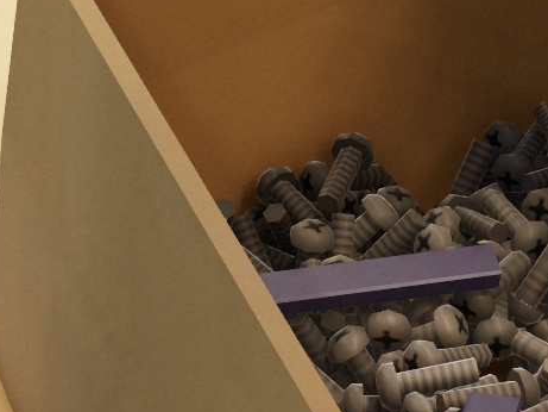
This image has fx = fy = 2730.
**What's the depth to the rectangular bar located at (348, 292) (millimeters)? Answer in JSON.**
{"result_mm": 478}

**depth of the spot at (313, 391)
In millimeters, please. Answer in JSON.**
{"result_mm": 358}

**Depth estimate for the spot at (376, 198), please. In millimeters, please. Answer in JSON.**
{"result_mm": 508}

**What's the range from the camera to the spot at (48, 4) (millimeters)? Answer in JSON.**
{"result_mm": 451}

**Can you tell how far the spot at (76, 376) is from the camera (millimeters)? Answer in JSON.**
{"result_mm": 463}

